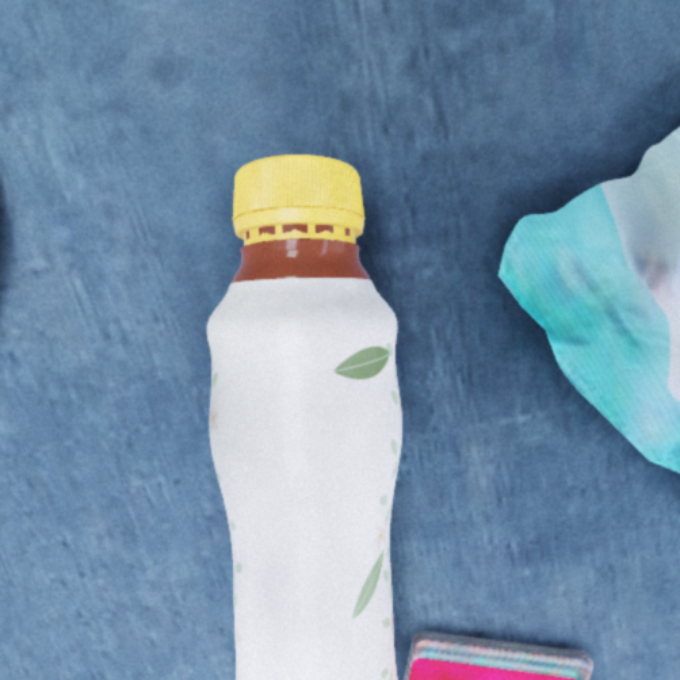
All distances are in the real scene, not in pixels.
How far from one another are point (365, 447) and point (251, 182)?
77 millimetres

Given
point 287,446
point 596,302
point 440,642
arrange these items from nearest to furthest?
point 287,446, point 596,302, point 440,642

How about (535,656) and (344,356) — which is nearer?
(344,356)

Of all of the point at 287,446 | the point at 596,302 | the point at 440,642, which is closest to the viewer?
the point at 287,446

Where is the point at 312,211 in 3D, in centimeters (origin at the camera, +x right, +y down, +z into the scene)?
(-0.8, -3.3, 11.0)

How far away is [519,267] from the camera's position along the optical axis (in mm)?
146

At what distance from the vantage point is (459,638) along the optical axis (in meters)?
0.169

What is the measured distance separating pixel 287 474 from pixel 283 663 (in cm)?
6.0

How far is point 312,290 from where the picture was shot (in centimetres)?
10.7

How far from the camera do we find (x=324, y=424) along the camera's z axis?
0.103 metres

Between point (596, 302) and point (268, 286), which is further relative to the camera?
point (596, 302)

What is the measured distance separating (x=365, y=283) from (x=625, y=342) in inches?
3.81

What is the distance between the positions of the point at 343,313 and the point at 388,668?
11.6cm

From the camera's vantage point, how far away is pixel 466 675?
0.548 ft

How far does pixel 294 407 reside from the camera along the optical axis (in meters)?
0.102

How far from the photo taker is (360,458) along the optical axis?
0.351 ft

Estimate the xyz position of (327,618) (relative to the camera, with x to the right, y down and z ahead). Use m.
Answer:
(-0.004, 0.080, 0.110)

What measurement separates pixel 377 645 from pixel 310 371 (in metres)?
0.090

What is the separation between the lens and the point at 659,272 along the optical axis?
13.5cm

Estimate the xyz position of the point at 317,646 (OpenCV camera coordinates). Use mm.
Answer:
(-7, 88, 110)

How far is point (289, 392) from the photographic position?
10.3cm

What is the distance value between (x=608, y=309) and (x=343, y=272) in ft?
0.314

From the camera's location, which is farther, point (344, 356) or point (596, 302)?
point (596, 302)
